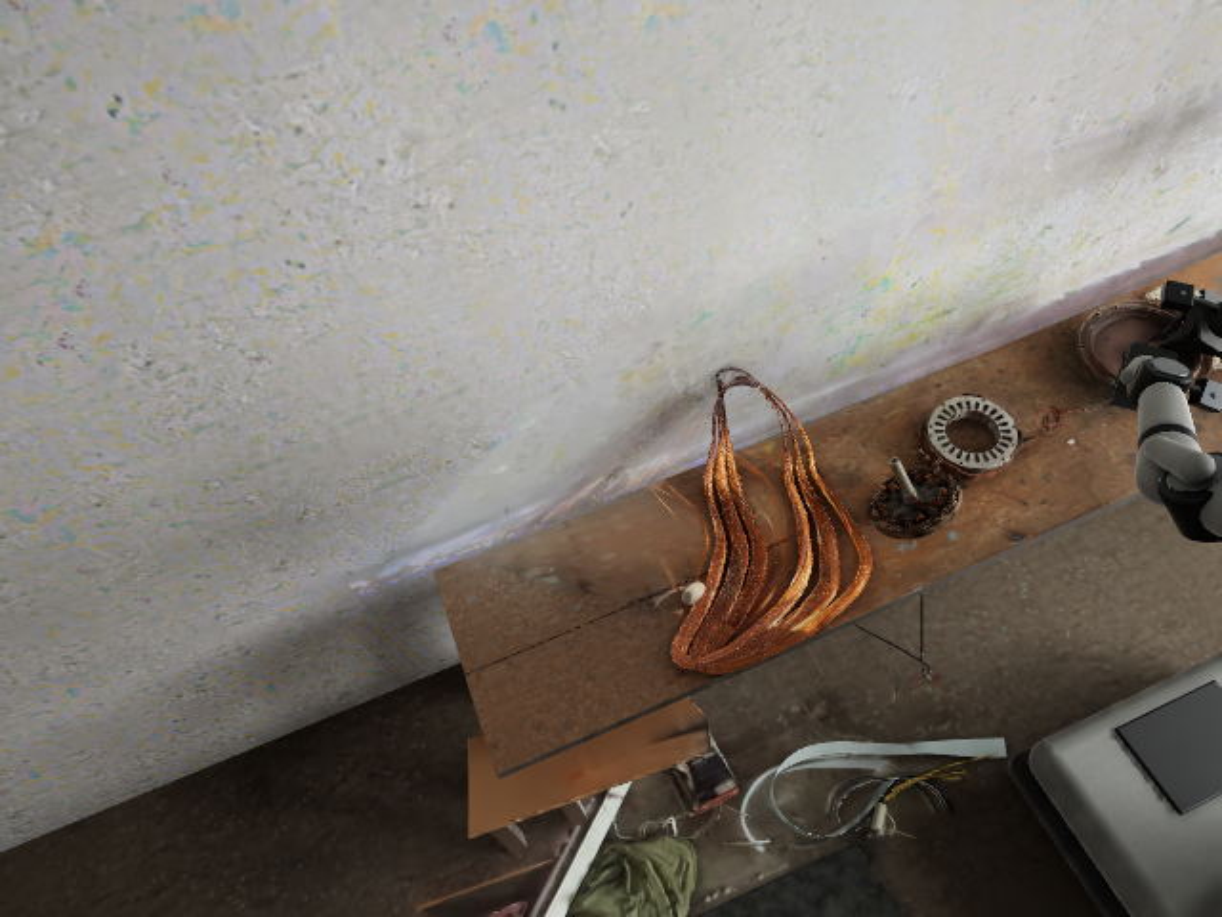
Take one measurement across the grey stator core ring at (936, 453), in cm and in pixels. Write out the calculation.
Actual size: about 14.5 cm
Edges: (936, 407), (1001, 471)
Size in pixels = sqrt((1001 - 936)^2 + (471 - 407)^2) = 91 px
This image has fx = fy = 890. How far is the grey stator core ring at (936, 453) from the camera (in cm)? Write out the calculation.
Distance = focal length * actual size / size in pixels = 890 * 14.5 / 91 = 141.8 cm
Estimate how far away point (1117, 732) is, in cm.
147.1
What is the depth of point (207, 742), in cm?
175.0
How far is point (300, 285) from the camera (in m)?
1.019
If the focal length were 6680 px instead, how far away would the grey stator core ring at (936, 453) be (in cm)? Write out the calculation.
Distance = focal length * actual size / size in pixels = 6680 * 14.5 / 91 = 1064.4 cm
